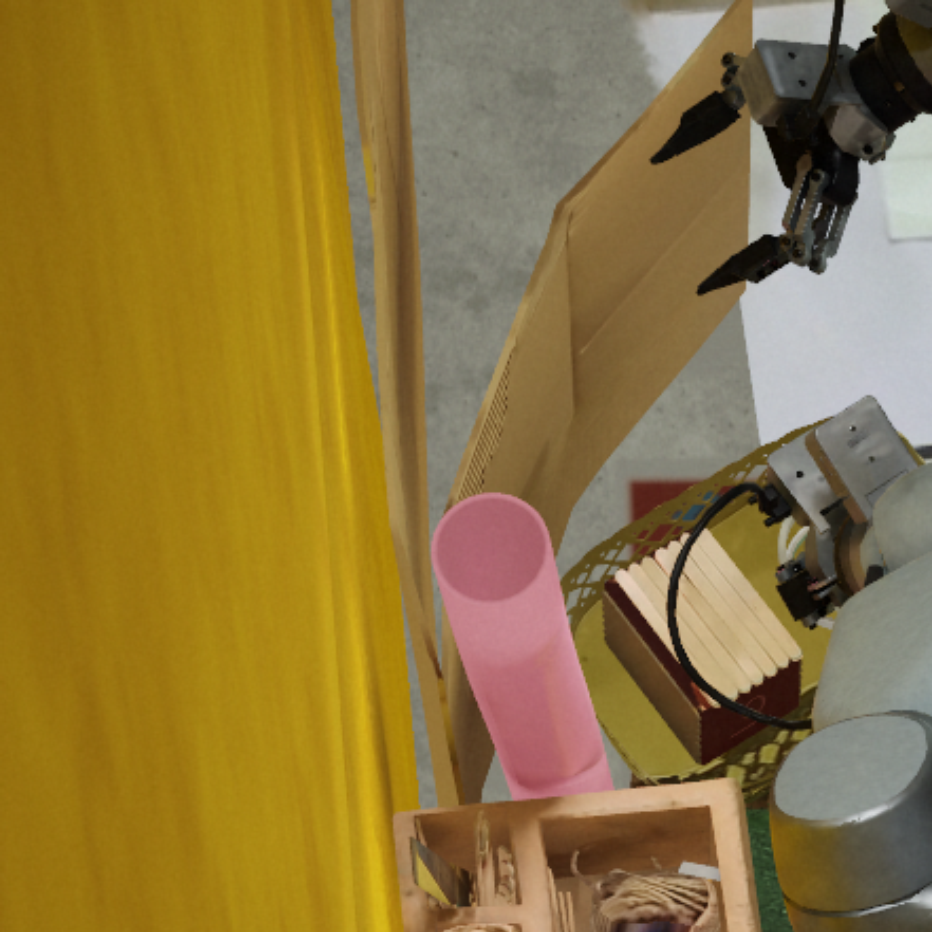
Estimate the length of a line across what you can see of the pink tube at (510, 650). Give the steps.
Physical size ≈ 5.9 cm
Endpoints: (463, 663), (570, 635)
Size in the image = √((570 - 463)² + (663 - 635)²) = 111 px
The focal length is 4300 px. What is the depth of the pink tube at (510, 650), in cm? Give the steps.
Depth = focal length × physical size / size in the image = 4300 × 5.9 / 111 = 228.6 cm
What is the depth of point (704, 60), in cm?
268.7
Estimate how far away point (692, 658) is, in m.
2.586
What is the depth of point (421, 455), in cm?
284.4
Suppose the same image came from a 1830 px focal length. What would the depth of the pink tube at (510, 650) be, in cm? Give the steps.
Depth = focal length × physical size / size in the image = 1830 × 5.9 / 111 = 97.3 cm
